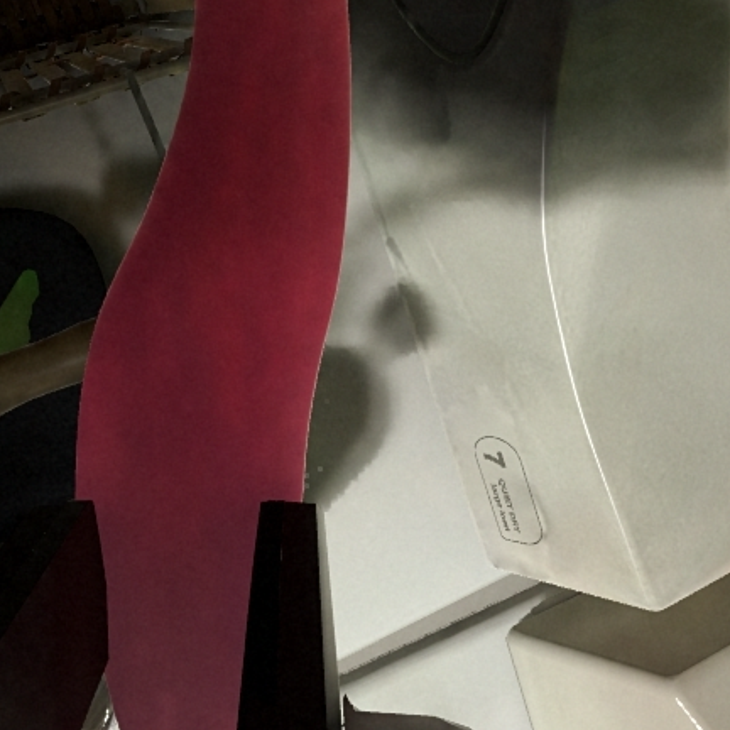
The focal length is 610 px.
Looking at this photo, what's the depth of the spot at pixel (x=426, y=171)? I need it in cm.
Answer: 28.4 centimeters.
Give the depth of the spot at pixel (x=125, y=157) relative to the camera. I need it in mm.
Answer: 275 millimeters.
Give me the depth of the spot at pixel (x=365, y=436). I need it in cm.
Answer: 32.7 centimeters.
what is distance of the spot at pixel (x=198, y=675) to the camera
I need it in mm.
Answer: 69 millimeters.
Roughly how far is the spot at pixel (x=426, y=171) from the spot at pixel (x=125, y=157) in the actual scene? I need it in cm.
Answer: 13.9 centimeters.
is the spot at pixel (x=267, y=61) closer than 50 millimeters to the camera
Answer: No.
